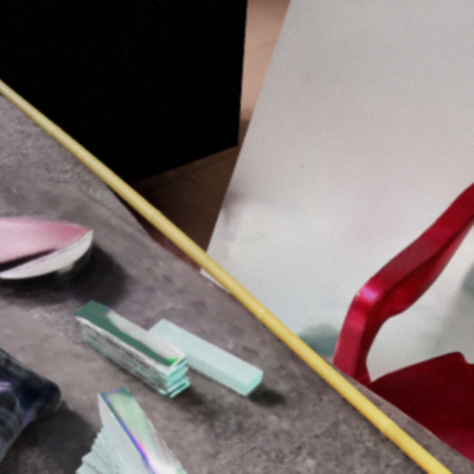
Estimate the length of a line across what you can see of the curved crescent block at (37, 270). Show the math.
True size ~ 3.3 cm
Edge pixels: (33, 260), (46, 289)
Size in pixels = sqrt((46 - 33)**2 + (289 - 260)**2) = 32 px
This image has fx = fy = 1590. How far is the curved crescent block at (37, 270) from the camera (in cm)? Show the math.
Depth = focal length * true size / size in pixels = 1590 * 3.3 / 32 = 164.0 cm
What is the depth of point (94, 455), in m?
1.393
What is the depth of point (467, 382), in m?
2.230
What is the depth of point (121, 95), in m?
3.065
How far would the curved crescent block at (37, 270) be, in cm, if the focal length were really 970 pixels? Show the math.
Depth = focal length * true size / size in pixels = 970 * 3.3 / 32 = 100.0 cm
